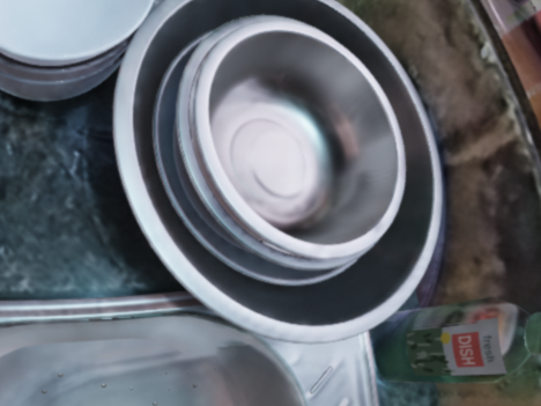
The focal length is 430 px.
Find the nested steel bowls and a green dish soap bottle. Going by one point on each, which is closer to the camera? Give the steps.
Nested steel bowls: pixel (258, 105), depth ≈ 35.1 cm
Green dish soap bottle: pixel (414, 355), depth ≈ 30.5 cm
Depths: 30.5 < 35.1
Closer to the camera: green dish soap bottle
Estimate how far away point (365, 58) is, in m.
0.38
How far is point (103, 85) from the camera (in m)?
0.34
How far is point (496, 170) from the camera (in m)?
0.32
